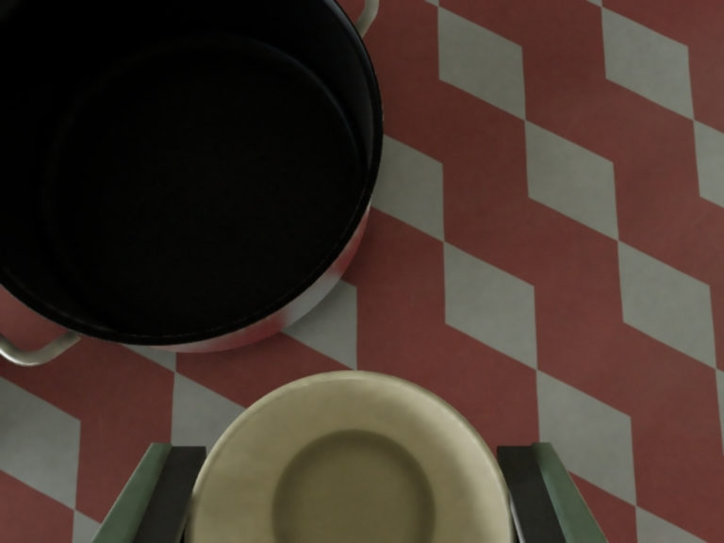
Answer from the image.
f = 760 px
- At what distance from the camera does the spot at pixel <636, 83> appear?
- 15.8 in
- At what distance from the camera does the spot at pixel <262, 212> appear?
- 15.1 in
- At what distance from the camera does the spot at pixel <677, 146> appear?
- 15.5 in
- At what distance from the camera does the spot at pixel <32, 307> appear?
- 11.4 in
- At what distance from the camera does the spot at pixel <167, 10> appear?
- 14.8 in
- At what distance from the camera does the spot at pixel <493, 228> appear?
- 15.2 in
- How much distance lies between the spot at pixel <262, 212> and the spot at pixel <493, 228>, point to point?
- 4.6 in
- From the camera, how far is the spot at pixel <547, 186>?
- 15.4 in
